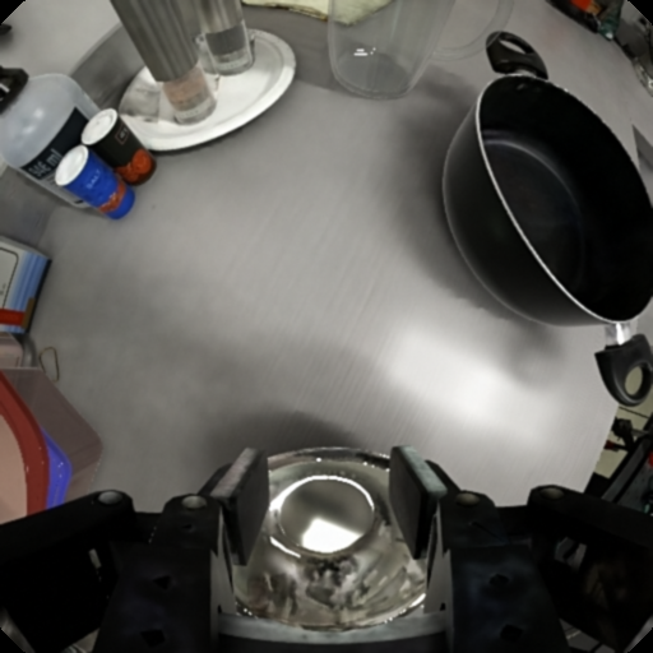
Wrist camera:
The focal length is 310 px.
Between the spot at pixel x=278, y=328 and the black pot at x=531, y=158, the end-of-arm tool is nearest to the spot at pixel x=278, y=328.
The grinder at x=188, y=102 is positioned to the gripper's left.
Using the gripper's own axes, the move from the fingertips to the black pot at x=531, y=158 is 25.2 cm right, 26.5 cm up and 17.1 cm forward.
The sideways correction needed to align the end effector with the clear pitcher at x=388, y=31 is 5.2 cm right.
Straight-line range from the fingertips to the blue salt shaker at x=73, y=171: 29.2 cm.
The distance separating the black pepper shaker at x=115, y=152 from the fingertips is 30.3 cm.
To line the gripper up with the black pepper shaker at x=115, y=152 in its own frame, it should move 19.4 cm left and 21.3 cm up.
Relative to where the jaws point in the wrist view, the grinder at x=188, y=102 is 28.8 cm up.
